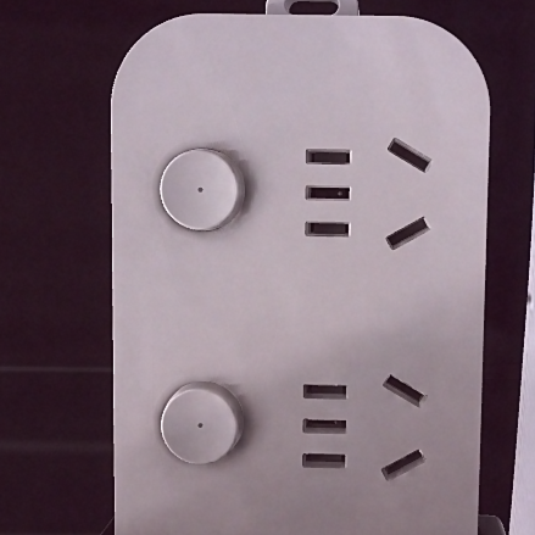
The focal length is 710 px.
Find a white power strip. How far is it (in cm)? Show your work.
Position in the image: (261, 467)
Opposite edges: (112, 288), (485, 288)
Apparent size = 485 - 112 = 373 px
Physical size ≈ 6.6 cm
Distance = focal length · physical size / apparent size = 710 · 6.6 / 373 = 12.6 cm
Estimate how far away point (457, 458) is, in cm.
12.8
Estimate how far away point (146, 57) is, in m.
0.124
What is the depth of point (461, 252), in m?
0.125
